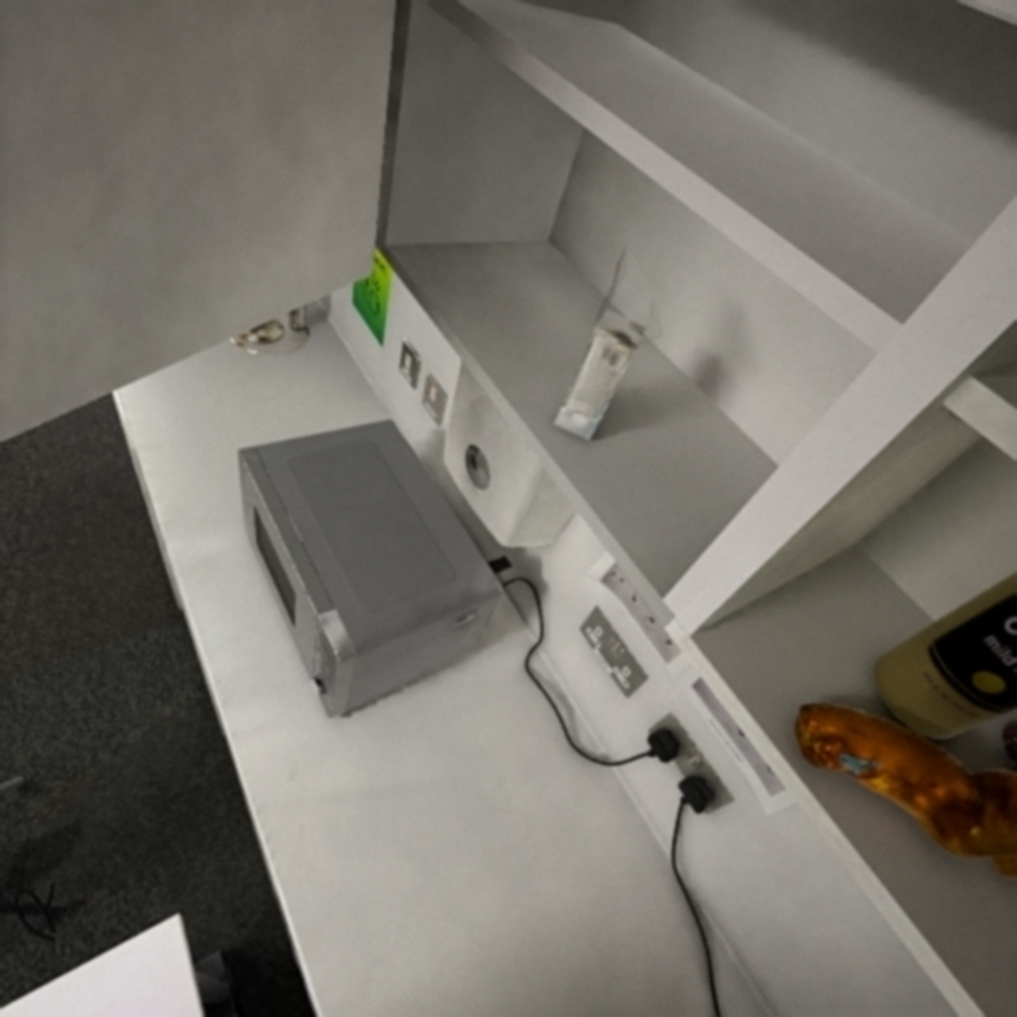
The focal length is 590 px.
estimated width of the microwave located at (x=353, y=507) ... 0.366 metres
line length the double wall socket located at (x=622, y=676) to the microwave located at (x=353, y=507) ... 0.539 metres
